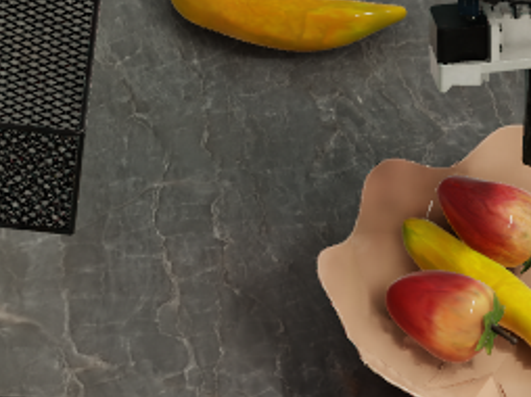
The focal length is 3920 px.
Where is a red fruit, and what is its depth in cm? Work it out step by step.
Pixel: (446, 331)
Endpoints: (403, 330), (497, 297)
Size in the image = sqrt((497 - 403)**2 + (330 - 297)**2) = 100 px
Actual size ~ 6.4 cm
Depth = focal length * actual size / size in the image = 3920 * 6.4 / 100 = 250.9 cm
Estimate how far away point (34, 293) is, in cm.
258.3
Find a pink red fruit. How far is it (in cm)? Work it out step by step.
Pixel: (486, 218)
Endpoints: (481, 253), (518, 188)
Size in the image = sqrt((518 - 481)**2 + (253 - 188)**2) = 75 px
Actual size ~ 4.9 cm
Depth = focal length * actual size / size in the image = 3920 * 4.9 / 75 = 256.1 cm
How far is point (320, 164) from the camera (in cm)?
265.0
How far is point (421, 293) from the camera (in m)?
2.476
